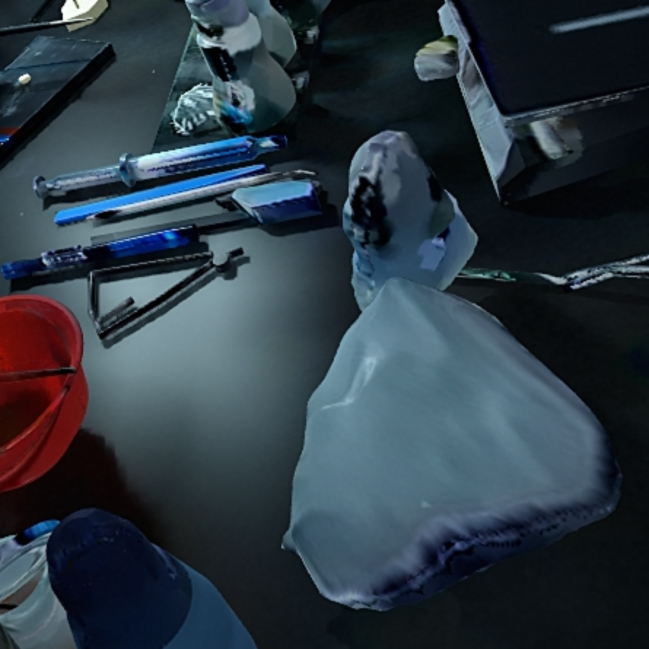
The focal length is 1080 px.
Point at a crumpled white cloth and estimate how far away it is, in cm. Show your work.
Location: (425, 371)
Endpoints: (316, 587), (536, 358)
Span in the image = √((536 − 316)² + (587 − 358)²) = 318 px
Physical span ≈ 11.8 cm
Distance = focal length × physical span / span in the image = 1080 × 11.8 / 318 = 40.1 cm
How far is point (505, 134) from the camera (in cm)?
56.4
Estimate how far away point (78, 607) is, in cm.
29.2
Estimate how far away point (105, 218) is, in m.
0.667
